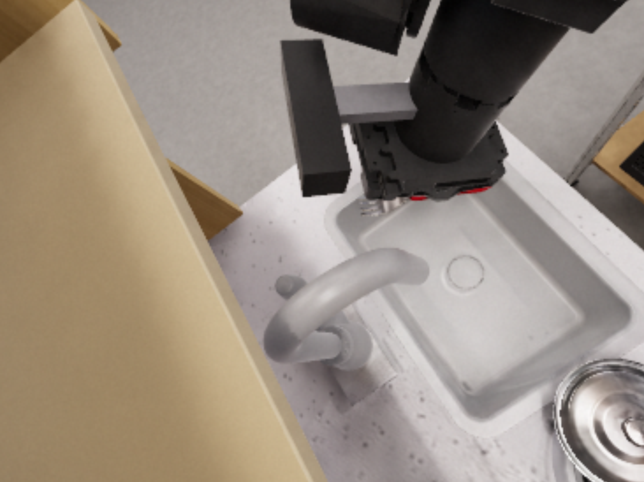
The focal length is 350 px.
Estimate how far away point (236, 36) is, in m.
1.402
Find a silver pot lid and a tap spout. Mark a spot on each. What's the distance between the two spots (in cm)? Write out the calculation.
Silver pot lid: at (600, 419), depth ≈ 24.5 cm
Tap spout: at (280, 333), depth ≈ 15.5 cm
Gap across the image ≈ 22.6 cm
Depth gap = 24.5 - 15.5 = 9.0 cm
Distance = sqrt(gap across the image^2 + depth gap^2) = sqrt(22.6^2 + 9.0^2) = 24.3 cm
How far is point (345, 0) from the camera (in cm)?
14.3
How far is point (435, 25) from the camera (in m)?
0.164
